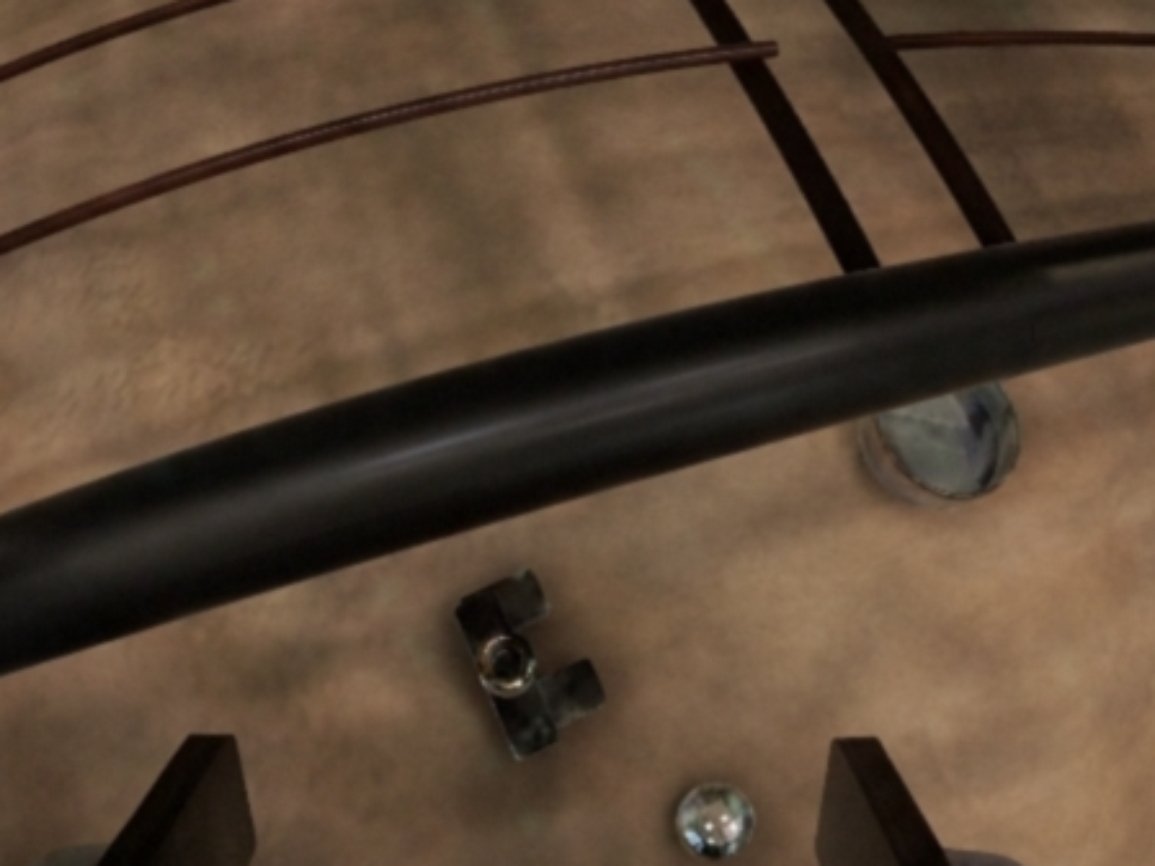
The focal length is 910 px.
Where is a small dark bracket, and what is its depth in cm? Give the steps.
Pixel: (488, 637)
Edges: (497, 583), (561, 726)
Size in the image = √((561 − 497)² + (726 − 583)²) = 157 px
True size ≈ 3.6 cm
Depth = focal length × true size ÷ size in the image = 910 × 3.6 ÷ 157 = 20.9 cm
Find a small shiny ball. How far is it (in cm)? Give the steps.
Pixel: (718, 828)
Edges: (675, 822), (755, 822)
Size in the image = 755 − 675 = 80 px
True size ≈ 1.9 cm
Depth = focal length × true size ÷ size in the image = 910 × 1.9 ÷ 80 = 21.6 cm
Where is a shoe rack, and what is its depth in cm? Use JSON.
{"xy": [29, 614], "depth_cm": 6.7}
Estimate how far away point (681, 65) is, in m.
0.091
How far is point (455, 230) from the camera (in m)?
0.246
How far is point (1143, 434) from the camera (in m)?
0.244
